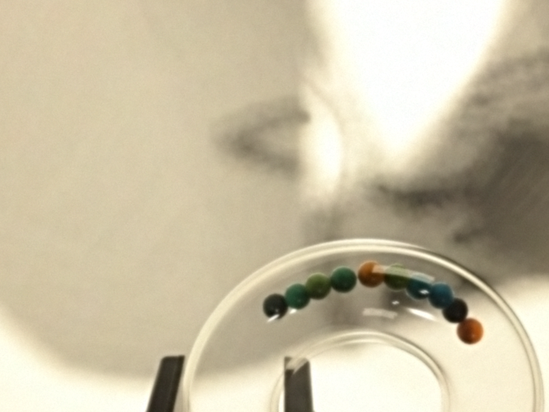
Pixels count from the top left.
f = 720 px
Could you figure out which of pixel 496,89 and the transparent ring at 486,331 is farther away?
pixel 496,89

What depth would a depth sensor at the camera report for pixel 516,272?
30.9 cm

Give the depth of pixel 60,87 relative to the camera.
28.8 cm

Along the viewing direction, how far away is pixel 400,71?
27.9 cm

What's the depth to pixel 301,105?
28.6 cm

please estimate depth for pixel 437,99
28.2 cm

Less than 40 cm from the camera: is that where pixel 231,251 is? Reply YES or NO.
YES

Pixel 496,89 is how far from the transparent ring at 486,331?
15.1 cm

